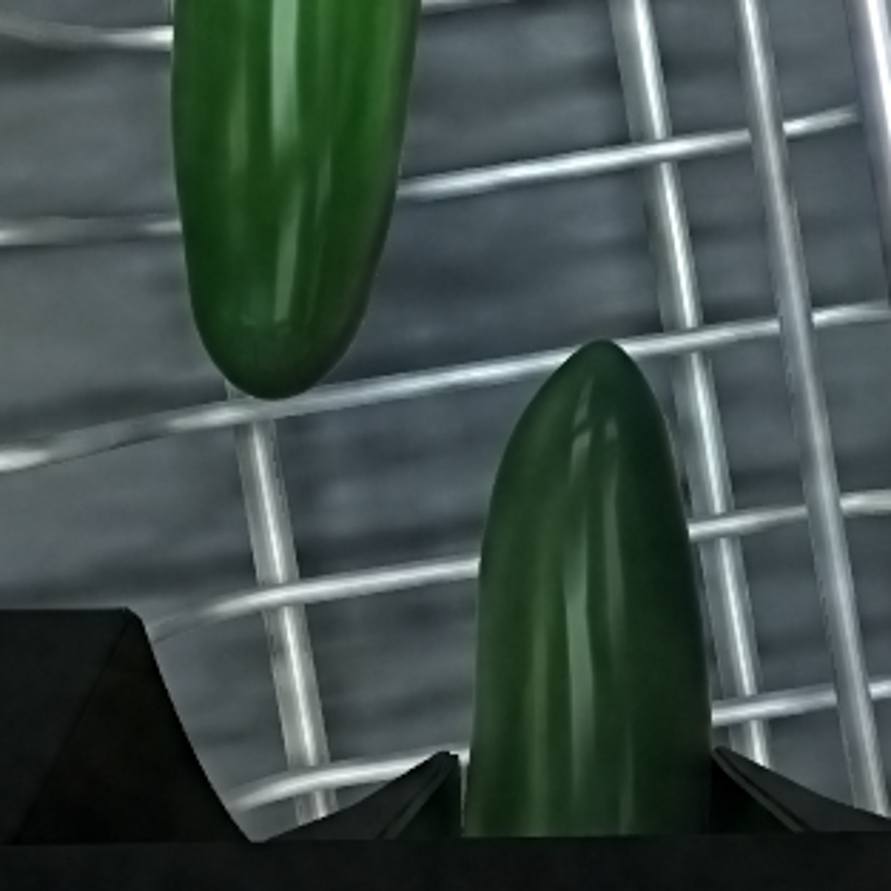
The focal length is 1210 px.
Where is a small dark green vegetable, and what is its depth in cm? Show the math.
Position in the image: (602, 704)
Opposite edges: (478, 587), (697, 587)
Size in pixels = 697 - 478 = 219 px
Real size: about 2.6 cm
Distance = focal length * real size / size in pixels = 1210 * 2.6 / 219 = 14.4 cm
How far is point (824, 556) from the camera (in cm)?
16.1
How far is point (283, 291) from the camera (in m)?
0.17
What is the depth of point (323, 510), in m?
0.22
